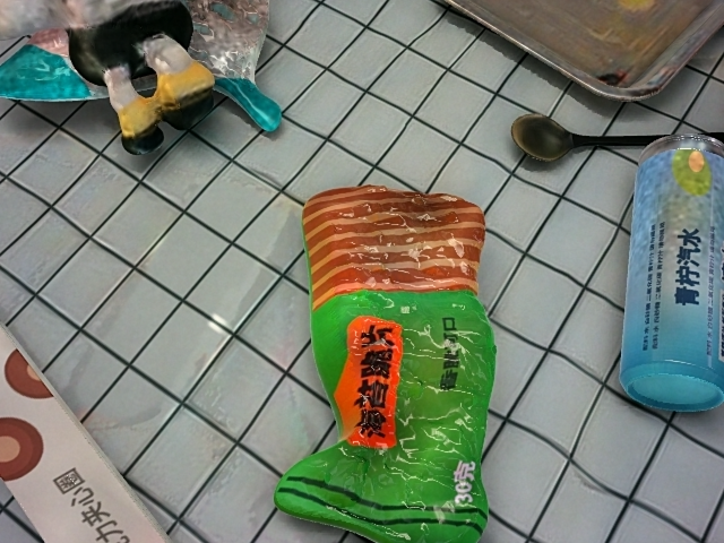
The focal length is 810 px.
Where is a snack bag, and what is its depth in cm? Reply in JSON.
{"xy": [395, 328], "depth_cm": 39.9}
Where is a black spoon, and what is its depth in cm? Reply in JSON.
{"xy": [532, 128], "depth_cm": 51.1}
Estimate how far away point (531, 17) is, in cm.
56.1
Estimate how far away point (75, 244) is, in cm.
48.2
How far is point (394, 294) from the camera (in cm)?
41.3
